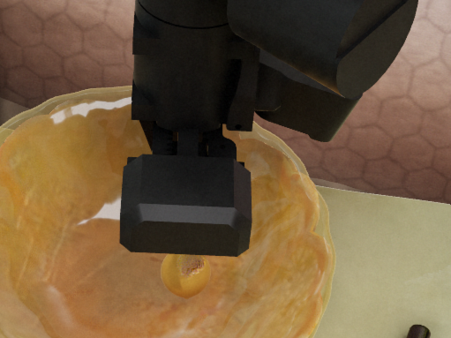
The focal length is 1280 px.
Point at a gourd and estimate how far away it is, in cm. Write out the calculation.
Location: (184, 273)
Edge pixels: (160, 276), (210, 276)
Apparent span = 210 - 160 = 50 px
Physical span ≈ 2.7 cm
Depth = focal length × physical span / apparent span = 1280 × 2.7 / 50 = 69.1 cm
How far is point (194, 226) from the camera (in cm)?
59.2
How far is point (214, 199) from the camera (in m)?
0.592
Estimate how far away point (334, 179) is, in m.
1.055
